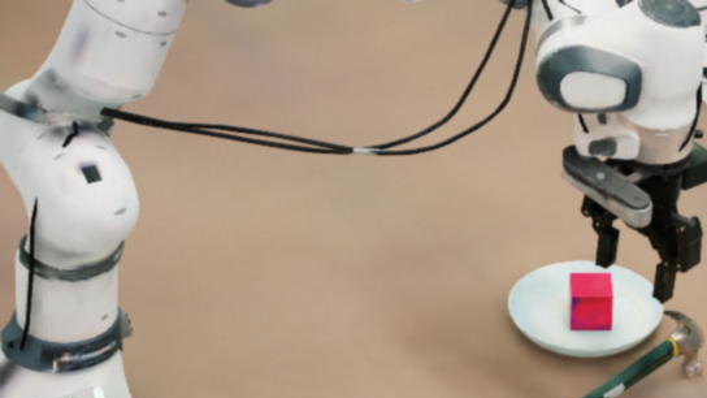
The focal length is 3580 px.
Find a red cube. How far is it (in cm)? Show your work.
Pixel: (588, 316)
Endpoints: (590, 273), (590, 330)
Apparent size = 330 - 273 = 57 px
True size ≈ 6.7 cm
Distance = focal length · true size / apparent size = 3580 · 6.7 / 57 = 420.8 cm
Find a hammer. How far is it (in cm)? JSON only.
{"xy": [685, 336], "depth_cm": 409.8}
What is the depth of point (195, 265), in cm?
431.2
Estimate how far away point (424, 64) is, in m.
4.709
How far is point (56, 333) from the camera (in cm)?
388.0
